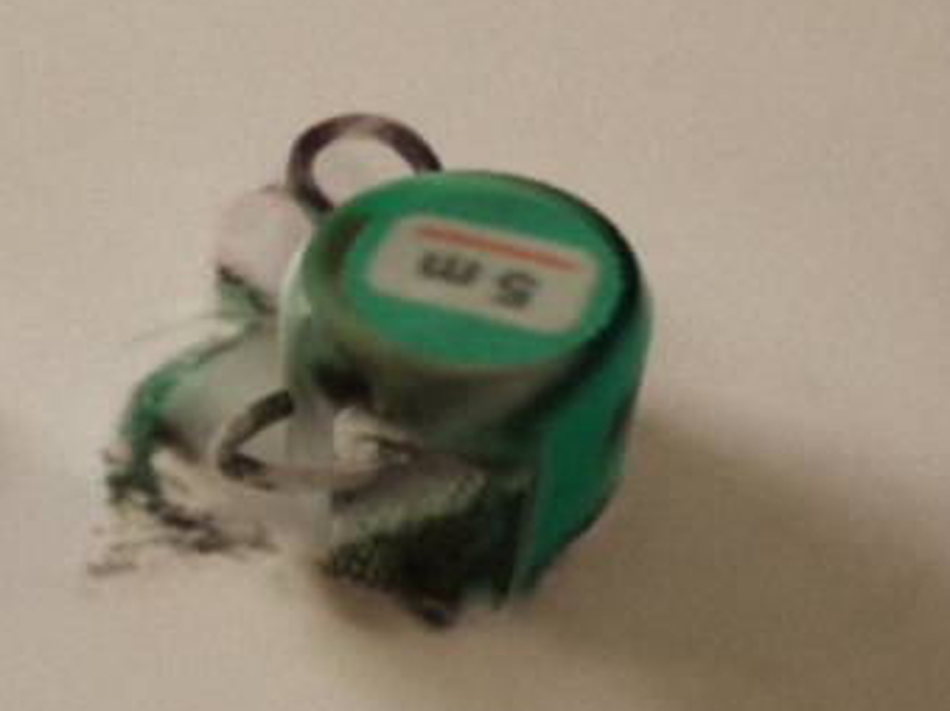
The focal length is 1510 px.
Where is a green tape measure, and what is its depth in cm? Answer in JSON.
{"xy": [446, 309], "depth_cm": 23.3}
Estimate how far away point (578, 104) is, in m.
0.35
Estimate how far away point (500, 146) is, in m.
0.34
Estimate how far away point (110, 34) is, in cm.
38.2
